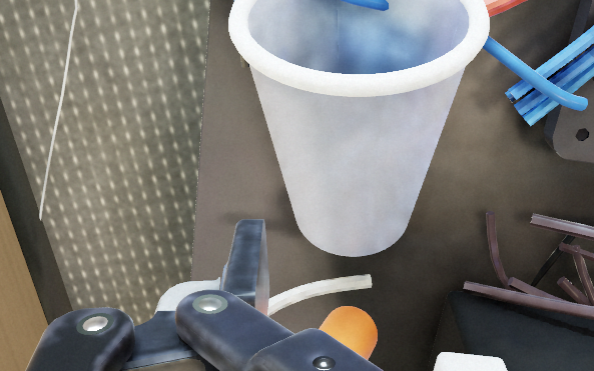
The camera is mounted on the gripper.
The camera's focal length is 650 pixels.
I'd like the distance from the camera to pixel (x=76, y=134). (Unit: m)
Pixel (x=76, y=134) sits about 1.059m away.

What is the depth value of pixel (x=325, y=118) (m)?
Maybe 0.207m.

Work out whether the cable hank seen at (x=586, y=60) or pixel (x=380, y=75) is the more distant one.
I'd go with the cable hank seen at (x=586, y=60).

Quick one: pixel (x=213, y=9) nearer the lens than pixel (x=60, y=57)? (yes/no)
yes

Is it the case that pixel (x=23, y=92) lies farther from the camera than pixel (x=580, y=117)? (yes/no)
yes

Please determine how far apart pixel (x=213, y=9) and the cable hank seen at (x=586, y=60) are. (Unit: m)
Just about 0.157m.

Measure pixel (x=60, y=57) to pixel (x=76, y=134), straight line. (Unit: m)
My estimate is 0.125m.

